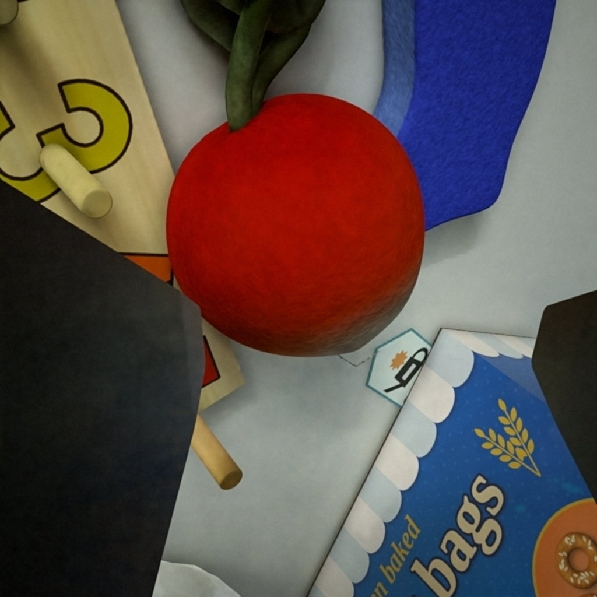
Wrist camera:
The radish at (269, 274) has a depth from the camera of 0.171 metres.
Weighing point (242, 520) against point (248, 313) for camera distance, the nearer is point (248, 313).
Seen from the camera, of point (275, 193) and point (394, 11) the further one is point (394, 11).
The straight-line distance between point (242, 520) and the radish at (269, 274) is 0.179 metres.
